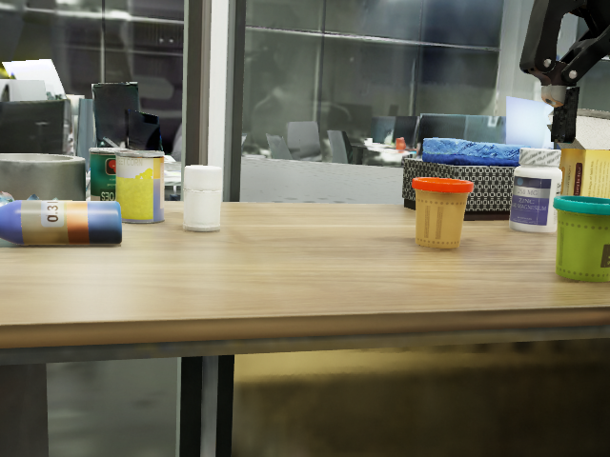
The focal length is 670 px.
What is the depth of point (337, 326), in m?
0.369
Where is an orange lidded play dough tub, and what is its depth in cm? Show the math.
Pixel: (436, 219)
Edge pixels: (438, 248), (442, 192)
Apparent size = √((442 − 438)² + (248 − 192)²) = 56 px
True size ≈ 4.8 cm
Depth = focal length × true size ÷ apparent size = 670 × 4.8 ÷ 56 = 57.4 cm
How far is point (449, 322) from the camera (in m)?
0.386
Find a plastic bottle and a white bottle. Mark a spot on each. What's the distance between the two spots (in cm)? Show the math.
Plastic bottle: at (17, 216), depth ≈ 49.0 cm
White bottle: at (539, 211), depth ≈ 66.2 cm
Difference in the image plane ≈ 43.9 cm
Depth difference = 66.2 − 49.0 = 17.2 cm
Distance = √(difference in the image plane² + depth difference²) = √(43.9² + 17.2²) = 47.1 cm
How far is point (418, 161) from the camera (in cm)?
78.3
